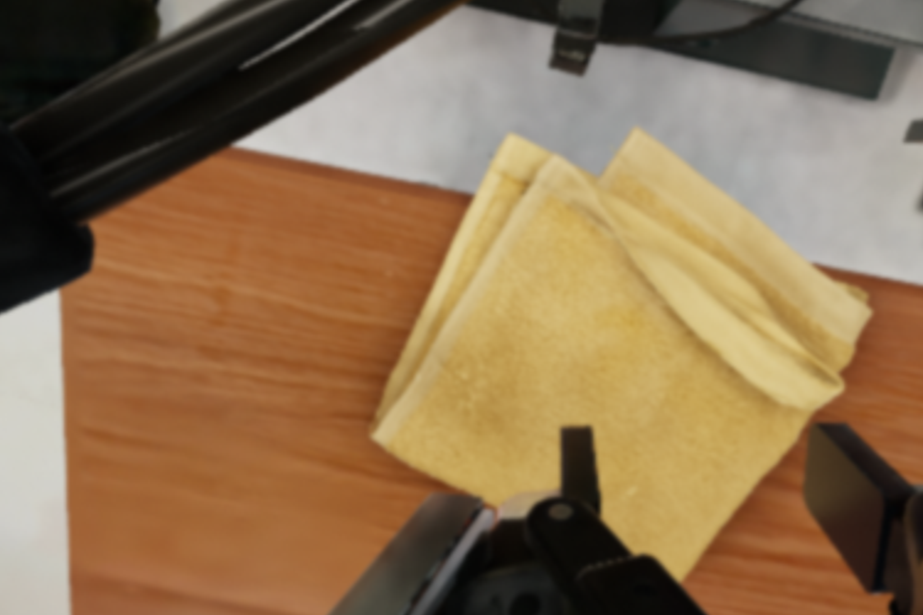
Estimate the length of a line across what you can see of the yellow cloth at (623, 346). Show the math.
Actual size: about 18.1 cm
Edge pixels: (445, 255), (797, 436)
Apparent size = sqrt((797 - 445)^2 + (436 - 255)^2) = 396 px
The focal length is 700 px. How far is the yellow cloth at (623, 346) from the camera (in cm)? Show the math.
Depth = focal length * actual size / apparent size = 700 * 18.1 / 396 = 32.0 cm
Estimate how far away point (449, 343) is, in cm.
32.2
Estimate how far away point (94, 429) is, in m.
0.358
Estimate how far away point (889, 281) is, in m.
0.331
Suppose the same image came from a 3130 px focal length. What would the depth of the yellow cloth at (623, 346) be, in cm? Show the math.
Depth = focal length * actual size / apparent size = 3130 * 18.1 / 396 = 143.1 cm
